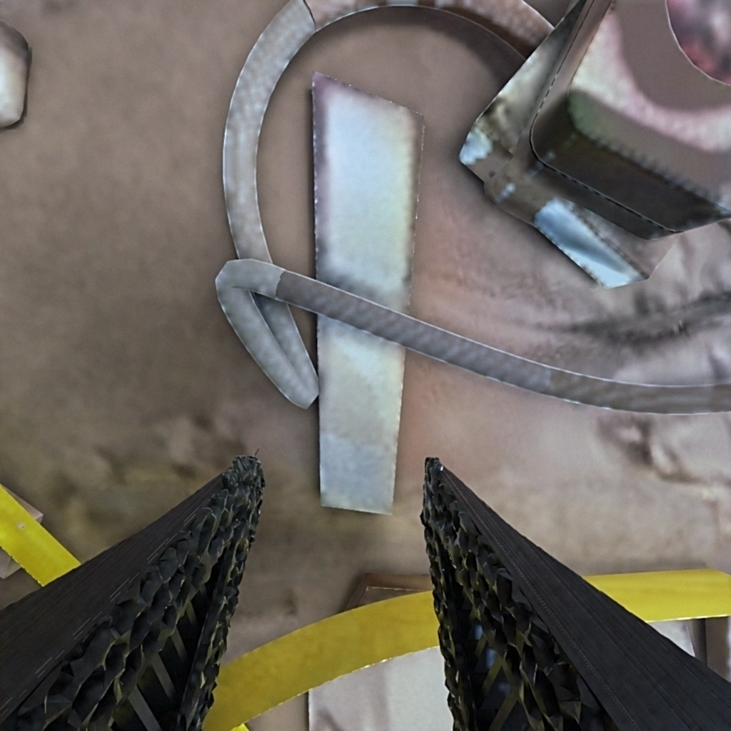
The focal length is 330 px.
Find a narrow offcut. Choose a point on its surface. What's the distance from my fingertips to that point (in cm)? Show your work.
Where the fingertips would meet: pixel (342, 475), depth: about 9.5 cm
Narrow offcut: pixel (363, 160), depth: about 9.8 cm
Ahead = object depth - fingertip depth = 9.8 - 9.5 = 0.3 cm
Right of the fingertips: about 0.6 cm
Down from the fingertips: about -9.4 cm
Total distance = sqrt(ahead^2 + right^2 + down^2) = sqrt(0.3^2 + 0.6^2 + (-9.4)^2) = 9.4 cm
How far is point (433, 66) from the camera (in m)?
0.102
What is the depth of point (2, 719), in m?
0.028
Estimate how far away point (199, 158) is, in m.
0.106
